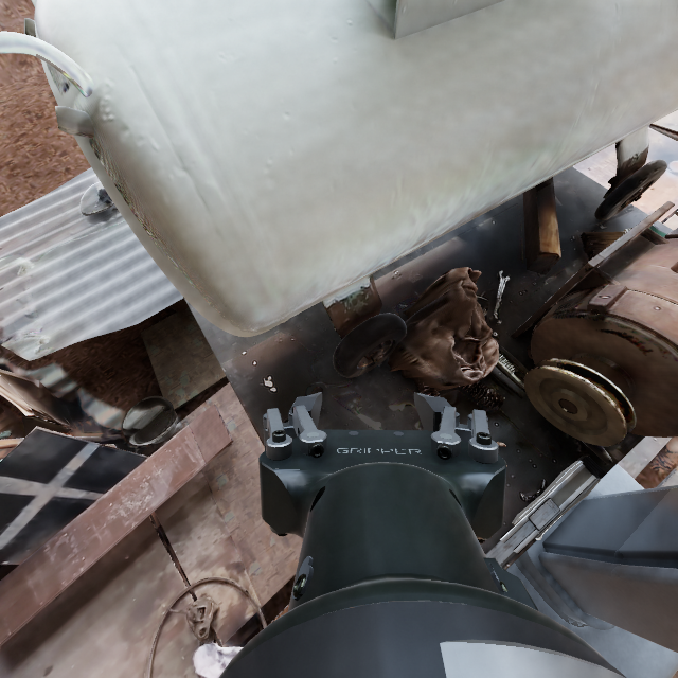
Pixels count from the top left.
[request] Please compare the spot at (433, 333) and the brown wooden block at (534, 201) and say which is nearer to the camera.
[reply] That's the spot at (433, 333).
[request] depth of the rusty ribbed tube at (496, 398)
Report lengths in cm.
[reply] Approximately 41.3 centimeters.
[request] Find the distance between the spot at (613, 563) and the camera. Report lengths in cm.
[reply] Estimated at 48.4 centimeters.
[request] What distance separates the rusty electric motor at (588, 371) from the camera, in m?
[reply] Around 0.309 meters.
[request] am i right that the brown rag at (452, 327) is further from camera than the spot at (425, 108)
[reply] Yep
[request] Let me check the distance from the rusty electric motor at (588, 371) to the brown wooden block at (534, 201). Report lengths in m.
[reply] My estimate is 0.369 meters.
